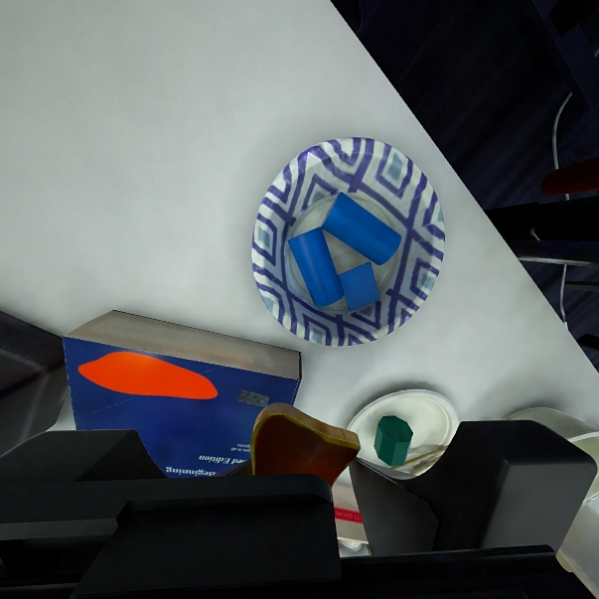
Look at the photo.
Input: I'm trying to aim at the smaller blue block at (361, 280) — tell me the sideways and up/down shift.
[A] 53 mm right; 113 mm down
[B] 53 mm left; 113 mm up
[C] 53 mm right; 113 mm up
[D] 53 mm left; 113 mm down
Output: [C] 53 mm right; 113 mm up
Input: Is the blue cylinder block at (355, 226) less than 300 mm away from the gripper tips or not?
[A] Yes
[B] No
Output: [A] Yes
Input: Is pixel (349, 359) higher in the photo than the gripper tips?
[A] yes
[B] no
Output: [A] yes
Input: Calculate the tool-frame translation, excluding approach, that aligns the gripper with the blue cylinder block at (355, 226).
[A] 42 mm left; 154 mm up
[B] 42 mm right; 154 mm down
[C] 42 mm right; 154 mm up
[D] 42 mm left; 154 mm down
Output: [C] 42 mm right; 154 mm up
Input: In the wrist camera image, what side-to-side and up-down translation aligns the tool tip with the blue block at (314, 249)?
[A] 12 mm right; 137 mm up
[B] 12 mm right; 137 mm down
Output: [A] 12 mm right; 137 mm up
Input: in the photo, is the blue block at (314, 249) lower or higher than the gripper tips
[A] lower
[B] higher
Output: [B] higher
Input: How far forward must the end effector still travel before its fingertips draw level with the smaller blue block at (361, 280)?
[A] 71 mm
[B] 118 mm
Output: [A] 71 mm
